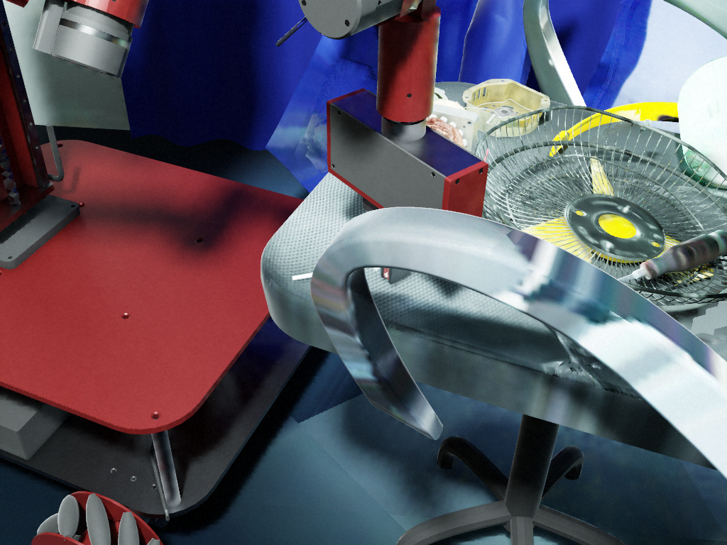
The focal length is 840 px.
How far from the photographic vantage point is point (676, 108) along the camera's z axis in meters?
1.05

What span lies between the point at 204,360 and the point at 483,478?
460 millimetres

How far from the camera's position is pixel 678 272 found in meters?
0.78

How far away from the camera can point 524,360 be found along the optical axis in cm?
72.8

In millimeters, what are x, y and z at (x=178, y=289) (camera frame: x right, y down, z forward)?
(-274, 25, 1242)

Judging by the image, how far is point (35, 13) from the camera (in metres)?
2.04

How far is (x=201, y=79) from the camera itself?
82.06 inches

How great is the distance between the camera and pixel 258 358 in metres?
1.39

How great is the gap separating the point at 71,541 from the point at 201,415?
0.27 metres

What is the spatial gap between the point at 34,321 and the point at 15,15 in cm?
117.8

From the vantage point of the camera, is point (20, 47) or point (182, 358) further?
point (20, 47)

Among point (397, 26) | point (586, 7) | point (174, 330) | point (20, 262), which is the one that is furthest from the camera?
point (586, 7)

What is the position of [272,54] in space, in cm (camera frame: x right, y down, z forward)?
(-21.8, -52.6, 202.1)

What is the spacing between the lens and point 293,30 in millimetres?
1198

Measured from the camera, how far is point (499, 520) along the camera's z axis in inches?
47.49

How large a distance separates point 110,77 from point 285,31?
0.48 meters

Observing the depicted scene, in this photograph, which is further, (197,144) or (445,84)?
(197,144)
